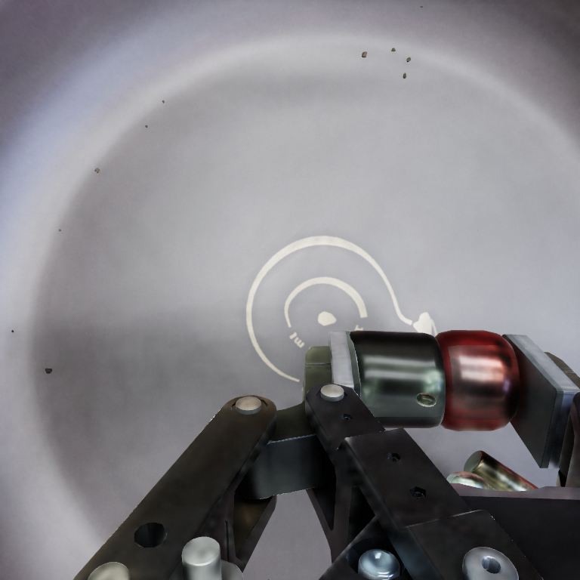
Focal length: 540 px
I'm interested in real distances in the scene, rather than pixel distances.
The straight-line distance between pixel (432, 315) and pixel (6, 131) is 17.5cm.
Pixel (432, 315) lies at roughly 20.5cm from the camera.
The segment joining pixel (569, 271) and pixel (67, 501) has a length of 20.8cm.
Seen from the camera, pixel (572, 516) lies at a depth of 8.8cm.
Pixel (569, 271) is at a depth of 20.6cm.
